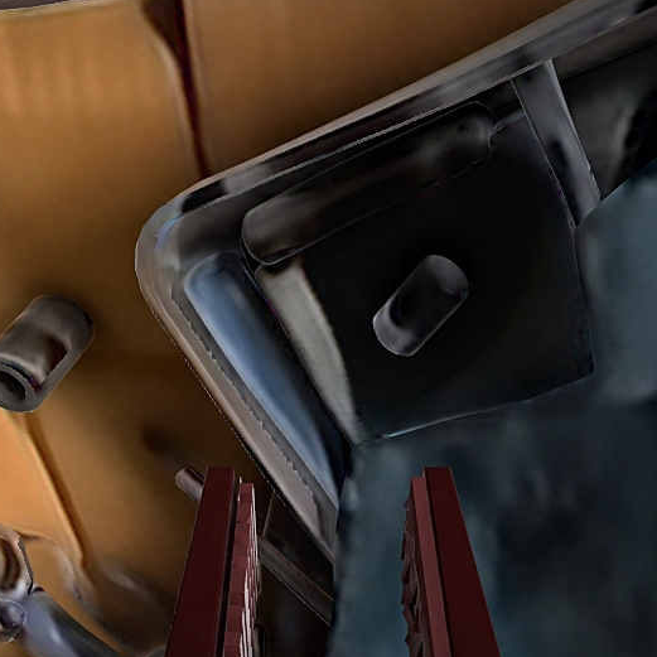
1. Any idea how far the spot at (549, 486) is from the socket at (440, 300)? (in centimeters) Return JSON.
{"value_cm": 6.1}
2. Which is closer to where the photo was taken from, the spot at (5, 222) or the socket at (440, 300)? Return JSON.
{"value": "socket at (440, 300)"}
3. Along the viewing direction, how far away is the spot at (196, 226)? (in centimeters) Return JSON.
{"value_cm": 22.6}
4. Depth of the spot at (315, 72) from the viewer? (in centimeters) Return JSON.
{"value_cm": 20.7}
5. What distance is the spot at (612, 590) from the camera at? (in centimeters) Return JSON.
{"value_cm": 22.4}
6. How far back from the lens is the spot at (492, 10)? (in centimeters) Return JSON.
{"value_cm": 19.0}
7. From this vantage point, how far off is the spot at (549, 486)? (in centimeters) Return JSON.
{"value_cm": 21.9}
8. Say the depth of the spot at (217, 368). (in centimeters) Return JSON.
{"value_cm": 23.3}
